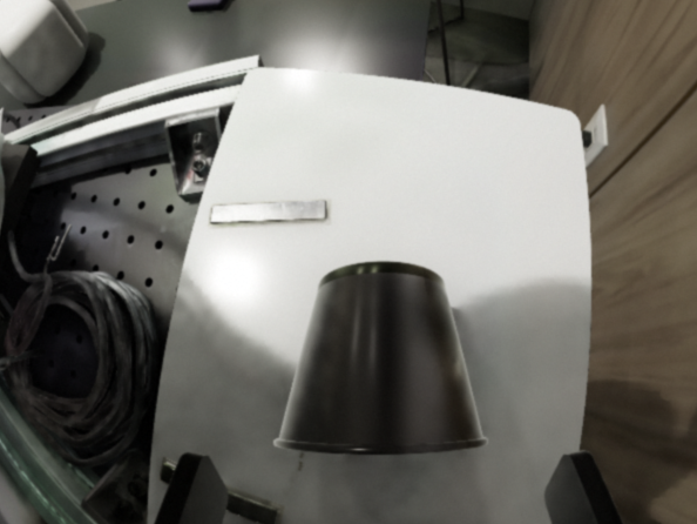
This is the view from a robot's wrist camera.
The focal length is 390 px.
(1) How far off is the white rounded cube at (46, 56) from whoever took this picture?
(A) 262 millimeters (B) 483 millimeters
Solution: (A)
(2) How far off is the dark cup at (343, 395) from whoever took this picture?
(A) 36 millimeters (B) 105 millimeters (C) 21 millimeters (D) 61 millimeters
Solution: (B)
(3) How far off is the grey cable coil at (113, 333) from whoever took this picture?
(A) 800 millimeters (B) 408 millimeters (C) 208 millimeters (D) 1569 millimeters
Solution: (C)
(4) How far off is the point at (345, 78) from whoever took this picture?
(A) 45 millimeters (B) 96 millimeters (C) 21 millimeters (D) 205 millimeters
Solution: (D)
(5) How far off is the point at (295, 307) from whoever took this picture?
(A) 667 millimeters (B) 174 millimeters (C) 341 millimeters
Solution: (B)
